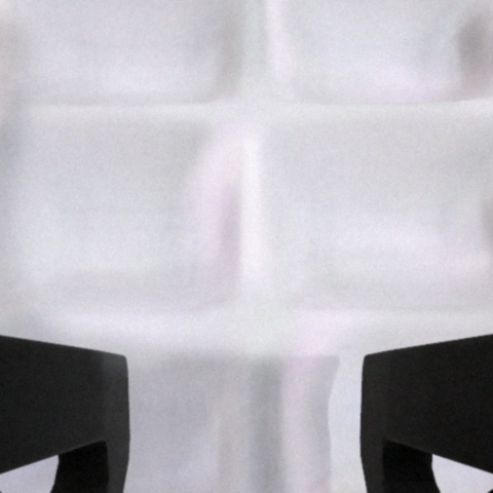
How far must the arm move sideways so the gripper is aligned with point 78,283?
29 mm to the left
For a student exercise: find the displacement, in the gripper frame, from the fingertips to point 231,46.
2 mm to the left / 51 mm up / 39 mm forward
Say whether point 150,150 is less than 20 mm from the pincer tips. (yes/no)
no
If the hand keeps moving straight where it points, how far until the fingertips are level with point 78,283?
approximately 27 mm
